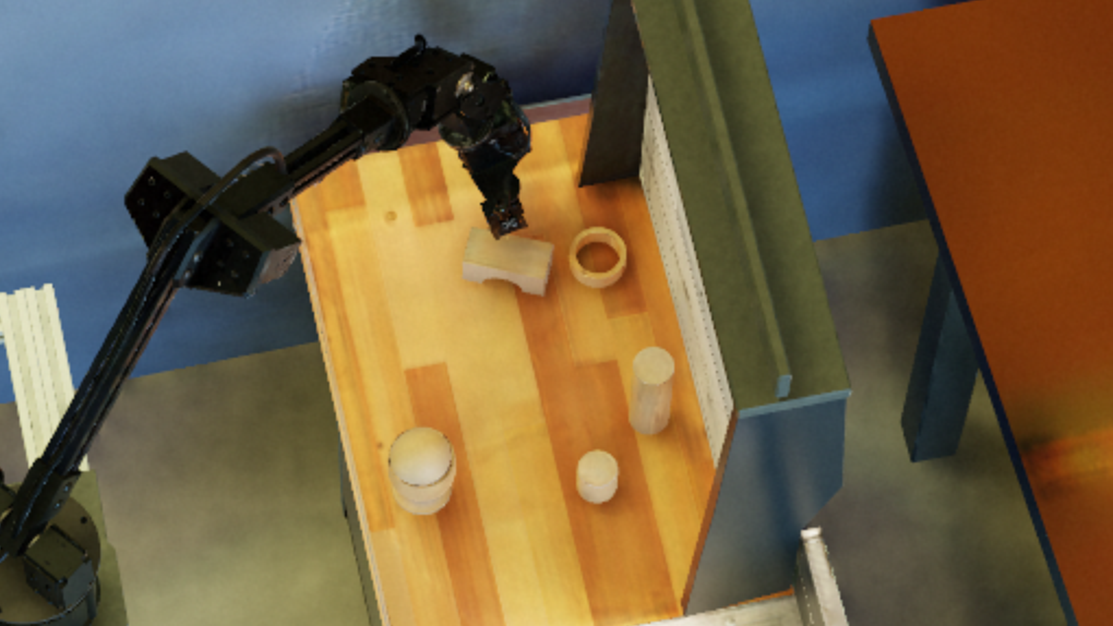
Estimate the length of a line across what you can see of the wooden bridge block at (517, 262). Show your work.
Actual span ≈ 6.1 cm
Edge pixels: (465, 252), (549, 269)
Apparent span = √((549 − 465)² + (269 − 252)²) = 86 px
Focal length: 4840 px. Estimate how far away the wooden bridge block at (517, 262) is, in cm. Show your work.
Distance from the camera = focal length × actual span / apparent span = 4840 × 6.1 / 86 = 343.3 cm
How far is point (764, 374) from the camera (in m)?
3.039
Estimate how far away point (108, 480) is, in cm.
397.0
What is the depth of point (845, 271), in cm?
406.3
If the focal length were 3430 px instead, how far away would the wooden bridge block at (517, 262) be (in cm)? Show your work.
Distance from the camera = focal length × actual span / apparent span = 3430 × 6.1 / 86 = 243.3 cm
